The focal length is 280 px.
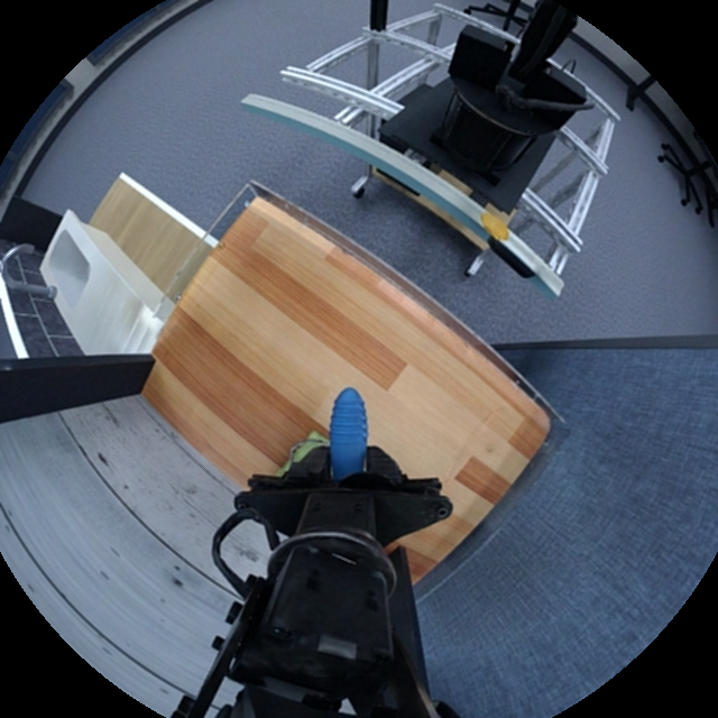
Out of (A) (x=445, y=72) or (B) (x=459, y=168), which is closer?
(B) (x=459, y=168)

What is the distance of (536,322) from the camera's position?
0.842m

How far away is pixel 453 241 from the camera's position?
2.743 feet

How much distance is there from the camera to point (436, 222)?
0.835 metres

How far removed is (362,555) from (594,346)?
398mm

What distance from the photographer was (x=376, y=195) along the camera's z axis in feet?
2.732

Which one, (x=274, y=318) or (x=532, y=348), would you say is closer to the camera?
(x=274, y=318)

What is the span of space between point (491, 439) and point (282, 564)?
0.240 m

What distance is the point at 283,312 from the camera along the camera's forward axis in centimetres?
24.6

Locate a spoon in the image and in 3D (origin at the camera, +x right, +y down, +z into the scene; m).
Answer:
[351, 453], at (-0.004, 0.056, 0.161)

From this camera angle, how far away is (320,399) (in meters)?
0.248

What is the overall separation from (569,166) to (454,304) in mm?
985

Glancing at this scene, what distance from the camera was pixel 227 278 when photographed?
245 millimetres

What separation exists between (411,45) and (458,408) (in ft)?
1.787

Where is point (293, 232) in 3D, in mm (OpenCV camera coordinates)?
(-62, -120, 244)

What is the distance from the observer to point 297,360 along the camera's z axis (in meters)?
0.247

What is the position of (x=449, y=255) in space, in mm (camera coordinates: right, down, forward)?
(293, -337, 837)

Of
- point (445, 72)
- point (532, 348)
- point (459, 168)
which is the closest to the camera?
point (459, 168)
